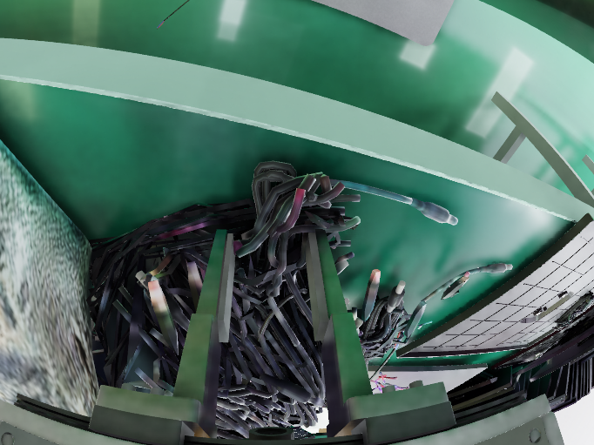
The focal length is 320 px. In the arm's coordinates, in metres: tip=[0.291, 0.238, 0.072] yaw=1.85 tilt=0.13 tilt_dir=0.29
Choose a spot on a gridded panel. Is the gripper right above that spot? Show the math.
Gridded panel: at (556, 286)
Where the gripper would land: (270, 230)
Offset right in the image ≈ 0.315 m
Offset up in the image ≈ -0.134 m
Image right, in the arm's axes = (cos(yaw), sin(yaw)) = (cos(1.85), sin(1.85)) = (-0.276, 0.961)
Image up, in the arm's axes = (-sin(yaw), cos(yaw)) = (-0.961, -0.276)
Move = offset right * image right + offset up * image up = 0.315 * (-0.276, 0.961) + (-0.134) * (-0.961, -0.276) = (0.042, 0.340) m
New position = tip + move = (0.291, 0.238) + (0.042, 0.340) = (0.333, 0.578) m
Distance to move = sqrt(0.042^2 + 0.340^2) = 0.343 m
Lined up (within 0.02 m)? 0.343 >= 0.02, so no
